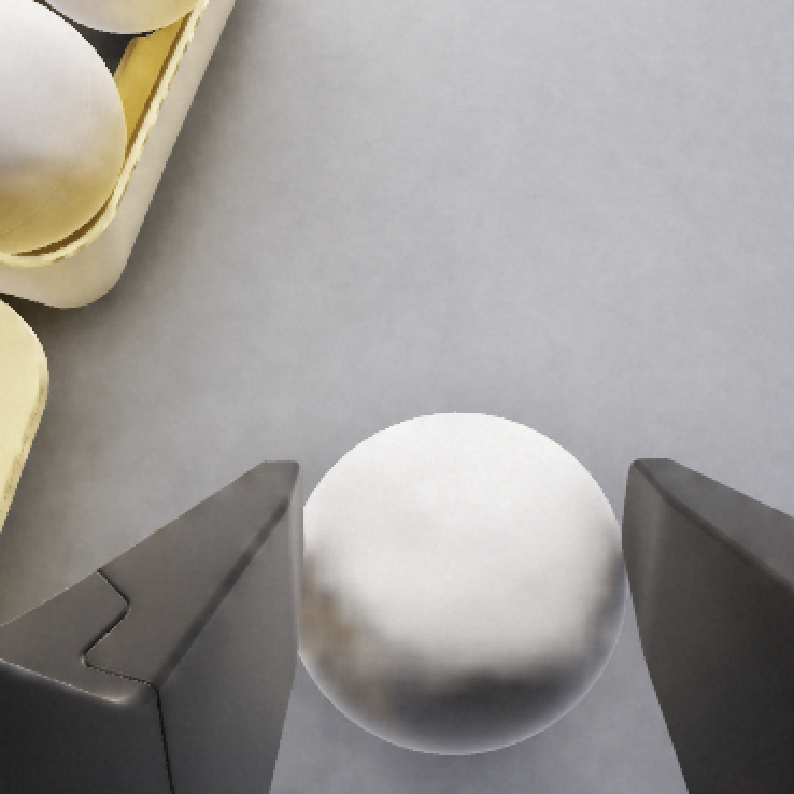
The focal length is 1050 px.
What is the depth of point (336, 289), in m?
0.17
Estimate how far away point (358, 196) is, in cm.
17.7
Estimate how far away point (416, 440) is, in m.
0.11
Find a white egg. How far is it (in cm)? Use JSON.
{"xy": [461, 549], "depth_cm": 9.7}
